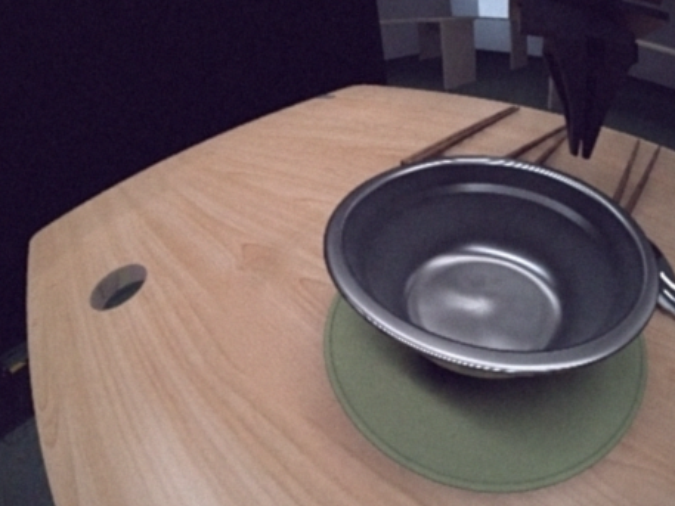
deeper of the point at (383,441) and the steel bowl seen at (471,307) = The steel bowl seen at (471,307)
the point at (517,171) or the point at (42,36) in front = The point at (517,171)
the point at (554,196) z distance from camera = 0.160 m
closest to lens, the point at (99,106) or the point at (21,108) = The point at (21,108)
